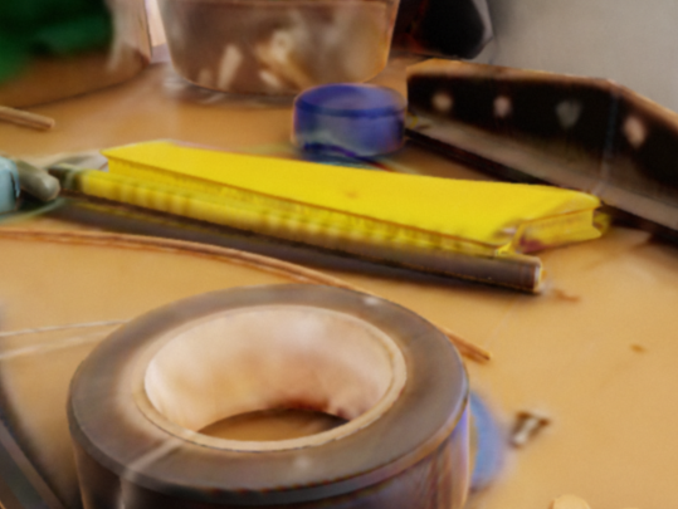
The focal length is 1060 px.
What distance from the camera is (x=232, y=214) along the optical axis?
0.27 metres

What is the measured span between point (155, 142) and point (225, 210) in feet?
0.15

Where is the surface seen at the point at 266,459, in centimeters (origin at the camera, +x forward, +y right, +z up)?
(14.8, -1.0, -2.9)

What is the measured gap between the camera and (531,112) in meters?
0.30

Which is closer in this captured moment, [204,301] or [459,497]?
[459,497]

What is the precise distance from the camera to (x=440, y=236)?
0.24 m

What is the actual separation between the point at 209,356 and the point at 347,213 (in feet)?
0.25

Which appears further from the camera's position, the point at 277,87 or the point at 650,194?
the point at 277,87

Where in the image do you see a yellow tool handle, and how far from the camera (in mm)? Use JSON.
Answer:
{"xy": [238, 182], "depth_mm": 268}

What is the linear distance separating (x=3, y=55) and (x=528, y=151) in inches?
7.10

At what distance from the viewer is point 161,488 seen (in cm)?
14.4

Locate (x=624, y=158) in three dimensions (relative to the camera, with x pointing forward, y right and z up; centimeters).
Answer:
(28.1, 7.6, 2.6)

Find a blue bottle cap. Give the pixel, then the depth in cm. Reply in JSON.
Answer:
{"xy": [341, 122], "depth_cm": 31.0}

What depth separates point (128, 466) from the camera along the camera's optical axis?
14.7cm

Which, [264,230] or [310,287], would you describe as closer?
[310,287]

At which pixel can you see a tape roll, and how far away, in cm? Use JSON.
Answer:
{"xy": [171, 376], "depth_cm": 18.0}

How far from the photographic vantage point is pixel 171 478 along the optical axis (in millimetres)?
145

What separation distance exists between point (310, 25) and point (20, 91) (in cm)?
10.1

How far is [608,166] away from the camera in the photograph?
11.26 inches

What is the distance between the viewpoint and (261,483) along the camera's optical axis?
143mm
